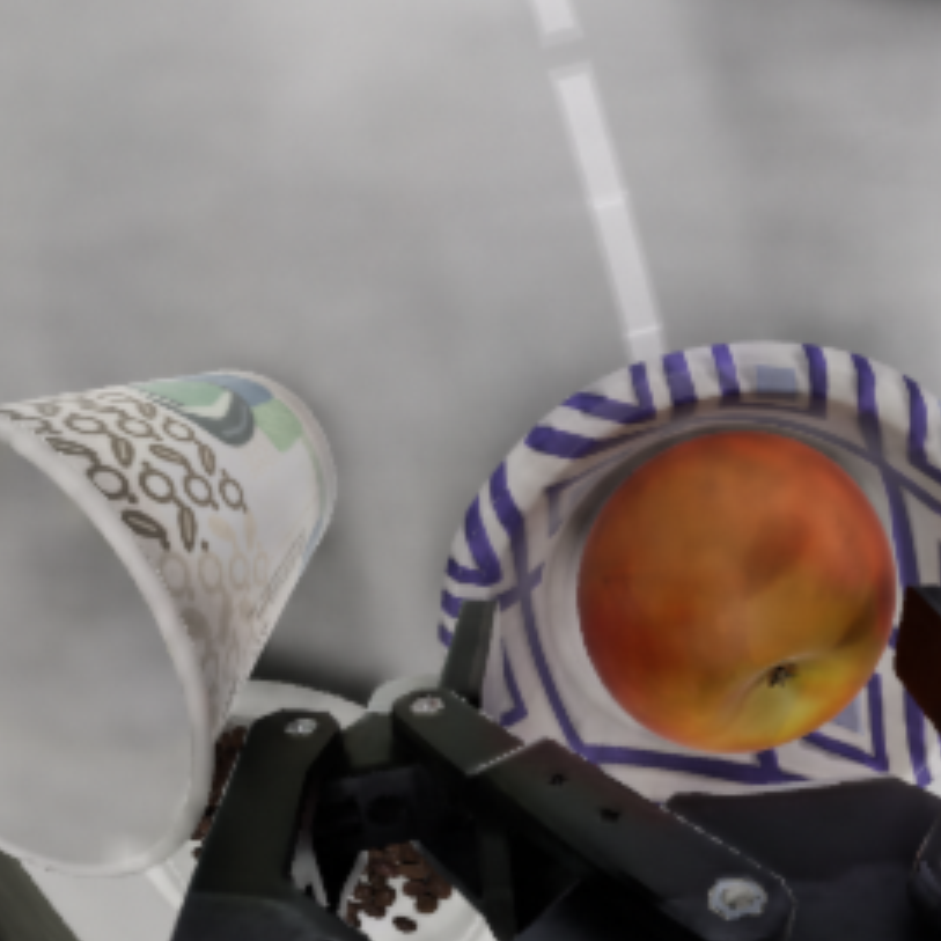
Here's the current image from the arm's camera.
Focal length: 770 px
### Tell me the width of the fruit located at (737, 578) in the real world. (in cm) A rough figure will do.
Approx. 7cm.

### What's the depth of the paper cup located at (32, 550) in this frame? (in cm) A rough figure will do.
Approx. 15cm.

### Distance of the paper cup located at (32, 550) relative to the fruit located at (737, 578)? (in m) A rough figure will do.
Approx. 0.16m.

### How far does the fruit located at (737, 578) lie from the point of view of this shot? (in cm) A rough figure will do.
Approx. 14cm.

